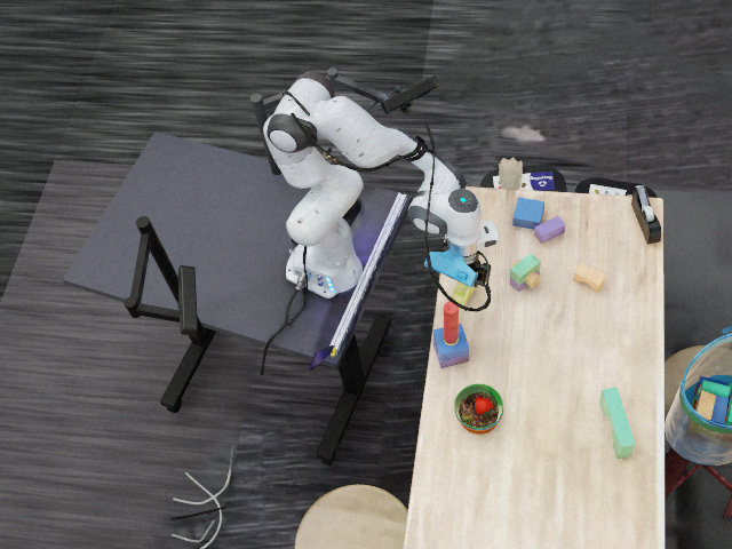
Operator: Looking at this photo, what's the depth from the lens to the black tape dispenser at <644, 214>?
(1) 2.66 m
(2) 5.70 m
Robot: 1
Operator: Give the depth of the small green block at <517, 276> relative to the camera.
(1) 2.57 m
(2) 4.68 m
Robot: 1
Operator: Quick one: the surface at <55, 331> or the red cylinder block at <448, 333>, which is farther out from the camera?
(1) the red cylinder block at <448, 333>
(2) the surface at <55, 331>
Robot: 2
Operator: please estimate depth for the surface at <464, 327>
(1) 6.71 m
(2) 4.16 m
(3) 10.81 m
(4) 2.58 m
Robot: 4
